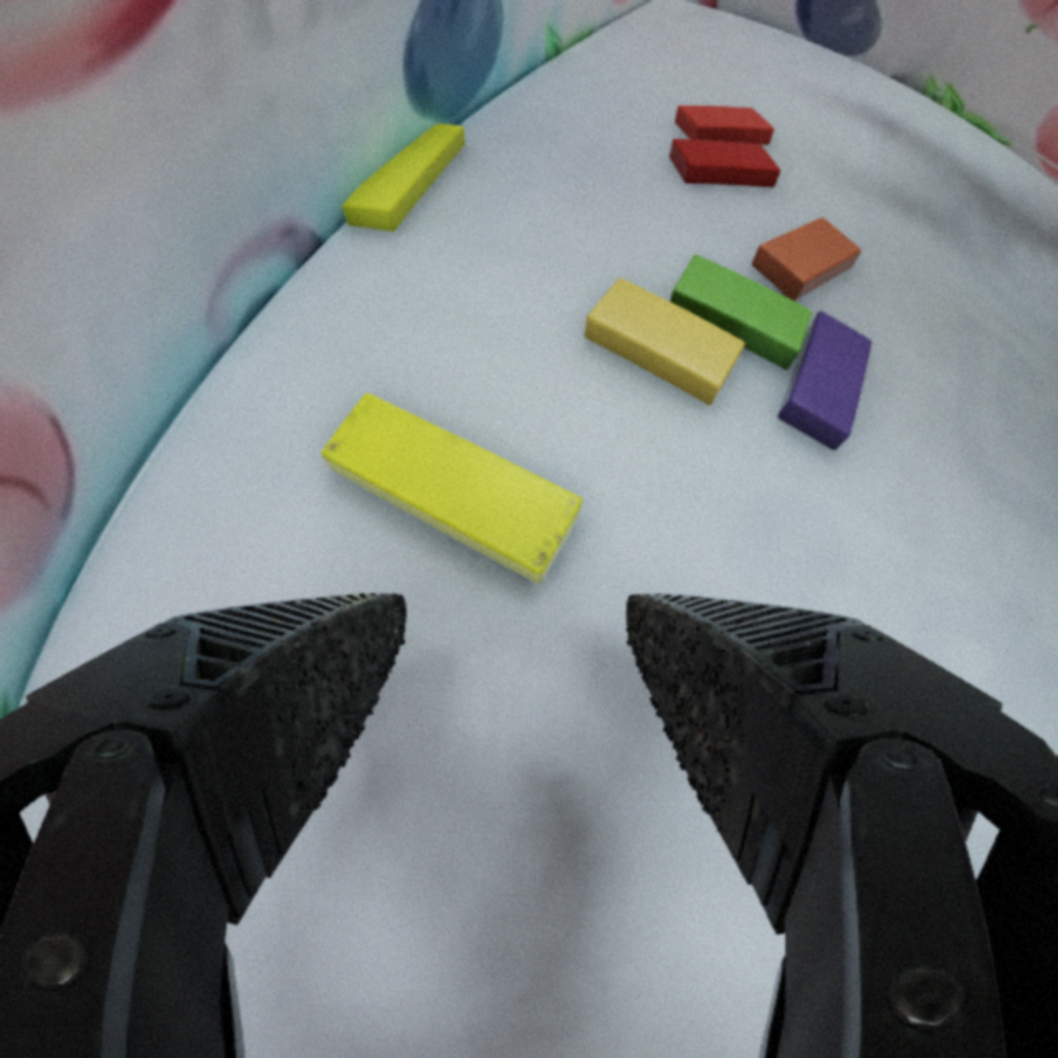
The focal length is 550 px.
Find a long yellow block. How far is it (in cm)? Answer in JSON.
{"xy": [390, 452], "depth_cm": 18.8}
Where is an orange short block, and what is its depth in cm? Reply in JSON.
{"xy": [792, 268], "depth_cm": 22.1}
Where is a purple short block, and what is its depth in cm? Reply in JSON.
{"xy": [810, 392], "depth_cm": 19.7}
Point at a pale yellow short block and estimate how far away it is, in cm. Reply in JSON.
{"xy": [635, 321], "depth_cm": 20.8}
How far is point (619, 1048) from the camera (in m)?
0.13
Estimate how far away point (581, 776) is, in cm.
16.6
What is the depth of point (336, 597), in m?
0.10
